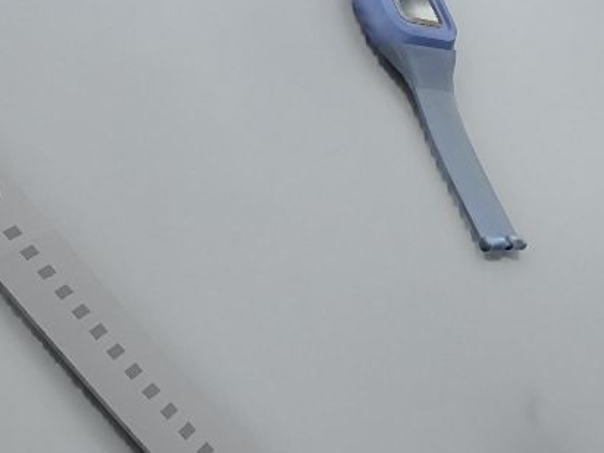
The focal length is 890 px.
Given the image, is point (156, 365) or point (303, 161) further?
point (303, 161)

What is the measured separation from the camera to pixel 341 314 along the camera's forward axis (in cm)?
21.5

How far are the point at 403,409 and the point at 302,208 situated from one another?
0.06 meters

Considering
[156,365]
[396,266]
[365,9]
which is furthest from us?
[365,9]

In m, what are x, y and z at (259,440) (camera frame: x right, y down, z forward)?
(-0.009, 0.044, 0.182)

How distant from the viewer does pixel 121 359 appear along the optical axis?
169 millimetres

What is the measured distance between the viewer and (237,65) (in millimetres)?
244

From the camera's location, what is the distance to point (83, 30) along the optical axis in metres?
0.22

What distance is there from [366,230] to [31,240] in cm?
9.5

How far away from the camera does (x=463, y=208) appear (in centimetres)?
26.3

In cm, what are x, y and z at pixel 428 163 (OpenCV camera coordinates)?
(3.8, -1.9, 26.9)

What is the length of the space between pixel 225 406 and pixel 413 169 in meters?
0.11

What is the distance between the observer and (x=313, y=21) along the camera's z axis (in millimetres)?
276

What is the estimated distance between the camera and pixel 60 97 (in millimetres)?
203

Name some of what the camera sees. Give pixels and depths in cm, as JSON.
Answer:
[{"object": "blue watch", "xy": [419, 52], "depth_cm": 28.2}]

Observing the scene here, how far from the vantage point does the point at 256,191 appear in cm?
22.1

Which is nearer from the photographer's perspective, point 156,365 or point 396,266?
point 156,365

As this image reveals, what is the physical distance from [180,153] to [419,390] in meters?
0.08
